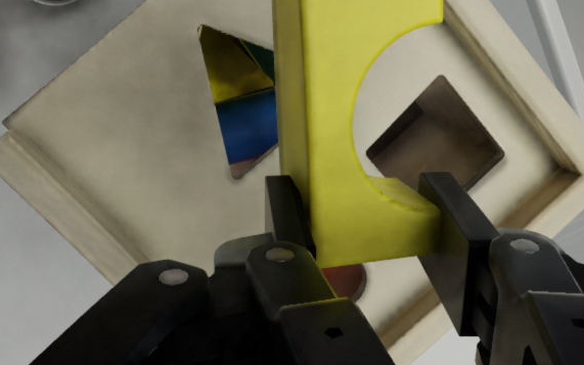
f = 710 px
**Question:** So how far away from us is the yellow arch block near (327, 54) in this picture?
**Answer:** about 0.140 meters

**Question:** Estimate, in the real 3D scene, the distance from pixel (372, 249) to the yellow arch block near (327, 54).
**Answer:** about 0.043 meters

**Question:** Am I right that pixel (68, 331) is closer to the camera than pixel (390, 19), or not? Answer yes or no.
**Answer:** yes

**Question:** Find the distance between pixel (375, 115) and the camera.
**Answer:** about 0.222 meters

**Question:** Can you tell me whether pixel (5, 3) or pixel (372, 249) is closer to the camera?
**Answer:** pixel (372, 249)

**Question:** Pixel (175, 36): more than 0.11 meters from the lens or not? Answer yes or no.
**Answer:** yes

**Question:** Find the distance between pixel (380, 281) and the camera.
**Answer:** about 0.235 meters

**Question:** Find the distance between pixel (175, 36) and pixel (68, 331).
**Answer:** about 0.123 meters

